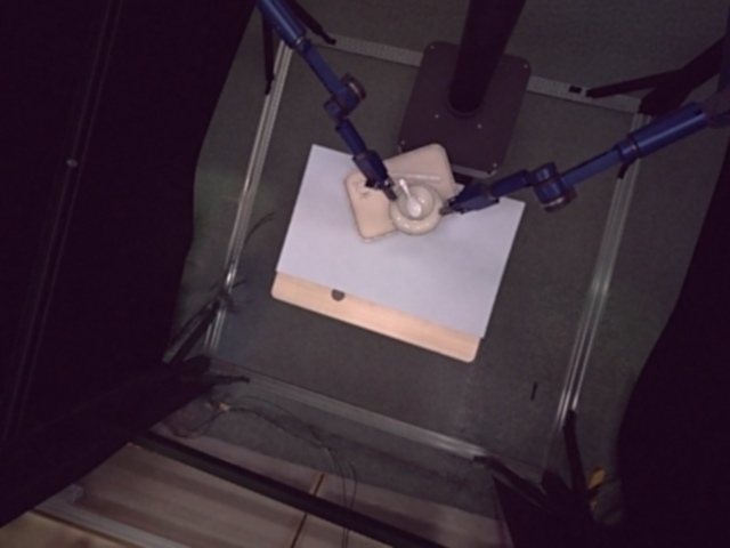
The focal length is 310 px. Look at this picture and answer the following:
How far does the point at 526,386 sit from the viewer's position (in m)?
1.712

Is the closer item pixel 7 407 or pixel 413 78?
pixel 7 407

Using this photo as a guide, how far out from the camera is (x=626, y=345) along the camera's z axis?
1.651m

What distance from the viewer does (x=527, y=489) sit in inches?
60.96

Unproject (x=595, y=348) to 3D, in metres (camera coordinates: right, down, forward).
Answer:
(1.235, 0.399, 1.670)

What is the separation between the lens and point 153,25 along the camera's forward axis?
1442 millimetres

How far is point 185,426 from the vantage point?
197.2cm

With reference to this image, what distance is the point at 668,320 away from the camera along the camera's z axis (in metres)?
1.620

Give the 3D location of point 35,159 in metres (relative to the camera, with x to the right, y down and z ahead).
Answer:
(-1.196, -0.416, 1.135)

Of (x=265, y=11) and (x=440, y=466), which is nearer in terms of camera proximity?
(x=265, y=11)

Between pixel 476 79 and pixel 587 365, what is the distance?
153.3 centimetres

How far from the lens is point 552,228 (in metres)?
1.707

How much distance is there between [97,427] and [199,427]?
829 mm

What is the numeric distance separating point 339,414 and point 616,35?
2589 millimetres

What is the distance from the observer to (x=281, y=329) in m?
1.899

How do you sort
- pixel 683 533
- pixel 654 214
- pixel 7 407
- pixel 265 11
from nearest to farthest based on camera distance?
pixel 265 11 < pixel 7 407 < pixel 683 533 < pixel 654 214

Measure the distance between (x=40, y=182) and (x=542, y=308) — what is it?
7.556ft

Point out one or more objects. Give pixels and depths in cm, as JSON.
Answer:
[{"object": "off-white bowl", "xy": [418, 194], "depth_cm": 104.6}]
